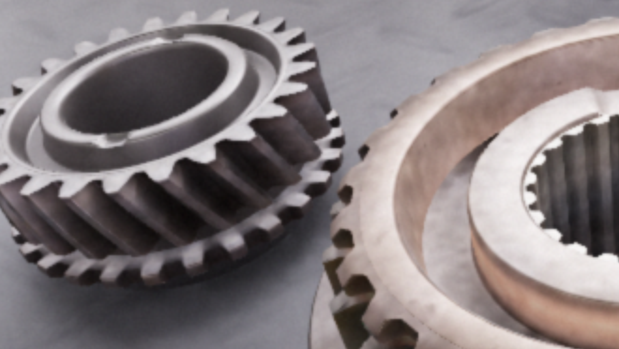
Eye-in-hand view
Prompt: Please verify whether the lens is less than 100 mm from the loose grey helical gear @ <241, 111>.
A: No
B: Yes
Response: A

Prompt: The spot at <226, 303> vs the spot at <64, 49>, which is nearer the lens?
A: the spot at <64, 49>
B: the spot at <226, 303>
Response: B

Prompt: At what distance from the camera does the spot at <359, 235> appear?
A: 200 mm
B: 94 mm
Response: B

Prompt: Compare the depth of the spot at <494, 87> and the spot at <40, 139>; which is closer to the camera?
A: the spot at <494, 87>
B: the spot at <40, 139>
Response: A

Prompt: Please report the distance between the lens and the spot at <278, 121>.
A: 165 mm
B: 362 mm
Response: A

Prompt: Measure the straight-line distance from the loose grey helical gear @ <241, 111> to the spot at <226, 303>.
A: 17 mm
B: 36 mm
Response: B

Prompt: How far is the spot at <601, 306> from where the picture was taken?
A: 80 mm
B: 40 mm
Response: A

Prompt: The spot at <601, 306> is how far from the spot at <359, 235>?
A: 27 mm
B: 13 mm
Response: A

